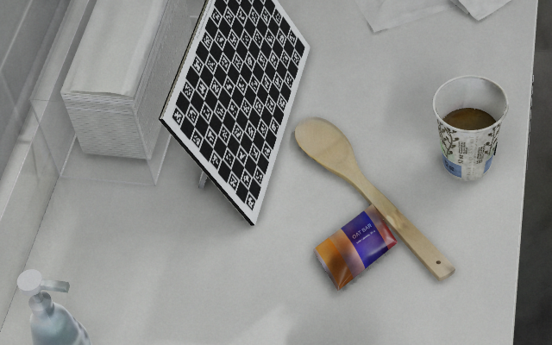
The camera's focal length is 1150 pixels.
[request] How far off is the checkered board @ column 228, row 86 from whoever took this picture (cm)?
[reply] 142cm
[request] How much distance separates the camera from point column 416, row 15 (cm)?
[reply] 162cm
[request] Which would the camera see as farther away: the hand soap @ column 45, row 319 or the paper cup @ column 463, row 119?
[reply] the paper cup
